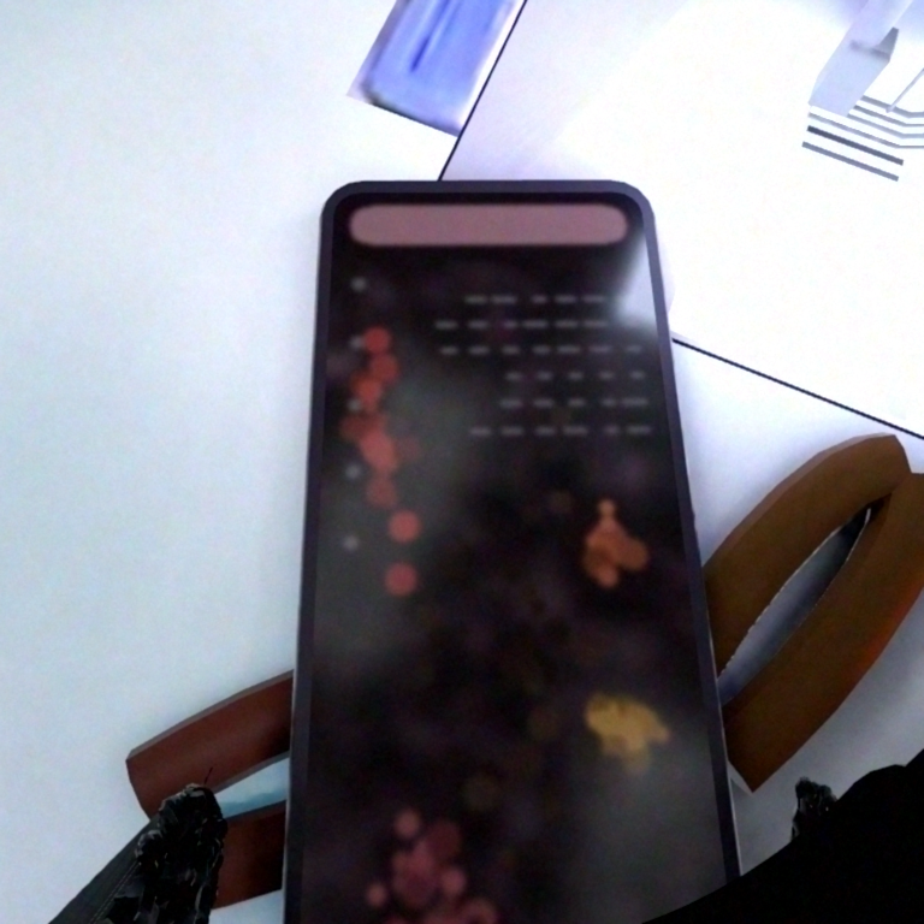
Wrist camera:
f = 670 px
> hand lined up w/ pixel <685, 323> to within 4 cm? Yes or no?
No
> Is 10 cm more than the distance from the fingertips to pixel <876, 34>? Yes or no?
No
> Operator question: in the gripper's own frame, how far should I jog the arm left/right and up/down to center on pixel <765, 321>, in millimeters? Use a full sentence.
To center pixel <765, 321> on the tool axis, the gripper moves 64 mm right and 57 mm up.
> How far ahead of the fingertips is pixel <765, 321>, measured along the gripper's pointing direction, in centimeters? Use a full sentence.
The gripper's remaining advance to be level with pixel <765, 321> is 8.3 cm.
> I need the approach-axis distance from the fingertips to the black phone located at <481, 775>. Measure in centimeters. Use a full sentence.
Projected onto the approach axis, the distance from the fingertips to the black phone located at <481, 775> comes to 0.6 cm.
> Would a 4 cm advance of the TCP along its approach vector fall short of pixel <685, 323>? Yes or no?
Yes
